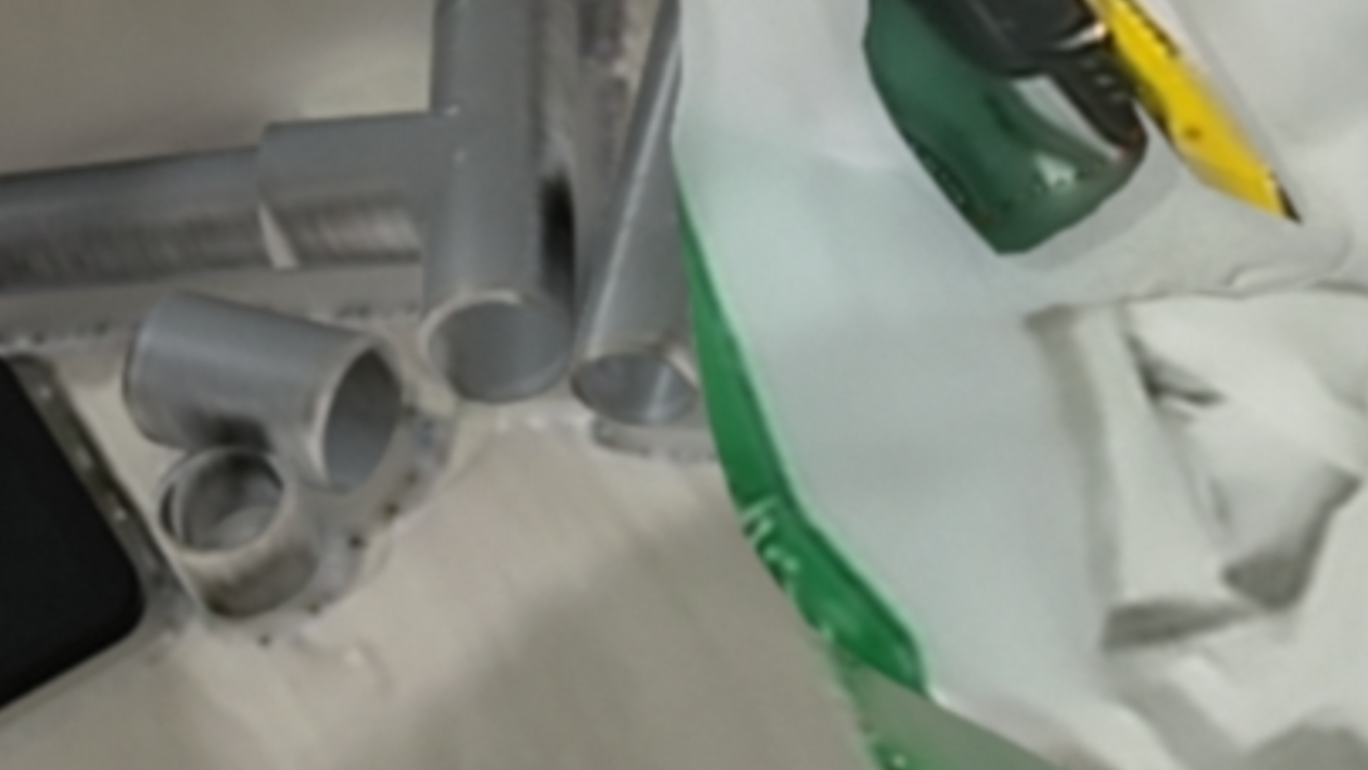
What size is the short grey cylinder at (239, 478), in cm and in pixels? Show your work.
True span ~ 6.1 cm
Edges: (208, 610), (280, 311)
Span in the image = sqrt((280 - 208)**2 + (610 - 311)**2) = 308 px
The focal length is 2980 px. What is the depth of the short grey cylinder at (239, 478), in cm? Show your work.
Distance = focal length * true span / span in the image = 2980 * 6.1 / 308 = 59.0 cm
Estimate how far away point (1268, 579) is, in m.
0.51
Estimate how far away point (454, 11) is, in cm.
64.2
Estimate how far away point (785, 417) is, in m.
0.55
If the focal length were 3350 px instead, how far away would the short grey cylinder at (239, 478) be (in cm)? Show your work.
Distance = focal length * true span / span in the image = 3350 * 6.1 / 308 = 66.3 cm
